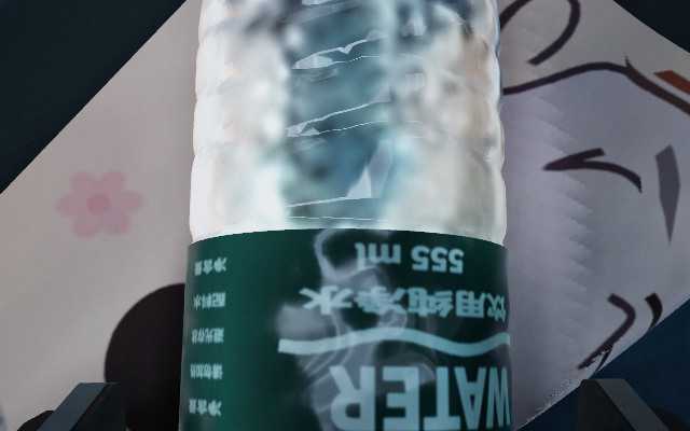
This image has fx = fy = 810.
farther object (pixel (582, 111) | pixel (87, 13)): Pixel (87, 13)
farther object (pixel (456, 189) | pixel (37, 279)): Pixel (37, 279)
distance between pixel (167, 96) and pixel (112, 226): 3.6 cm
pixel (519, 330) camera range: 17.8 cm
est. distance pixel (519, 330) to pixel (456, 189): 5.0 cm
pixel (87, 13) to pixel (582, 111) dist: 12.8 cm
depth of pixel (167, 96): 20.1 cm
